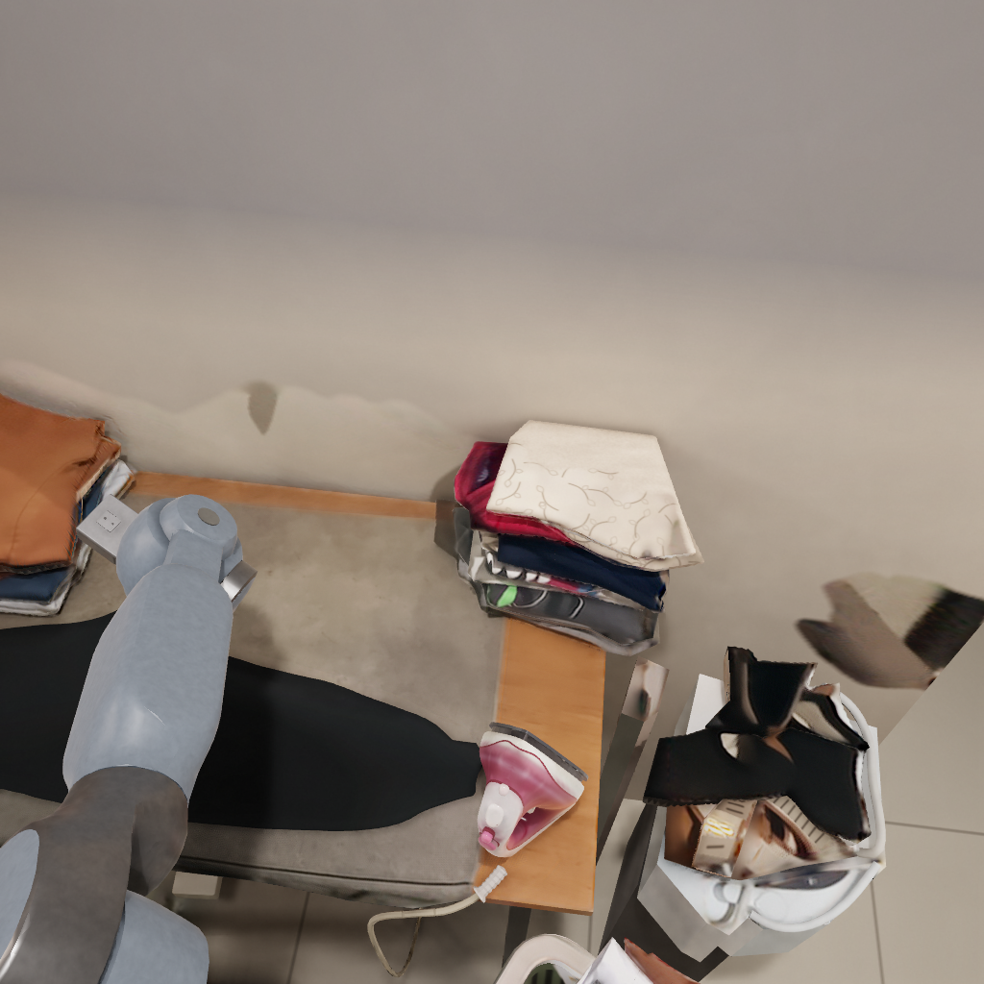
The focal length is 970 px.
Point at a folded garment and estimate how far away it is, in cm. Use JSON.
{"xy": [582, 613], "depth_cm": 107.5}
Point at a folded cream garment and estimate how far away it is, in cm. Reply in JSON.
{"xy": [644, 529], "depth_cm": 99.3}
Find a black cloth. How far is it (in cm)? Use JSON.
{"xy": [834, 811], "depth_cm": 114.4}
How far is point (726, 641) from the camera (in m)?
1.409
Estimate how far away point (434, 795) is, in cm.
100.3
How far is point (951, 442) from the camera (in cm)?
102.8
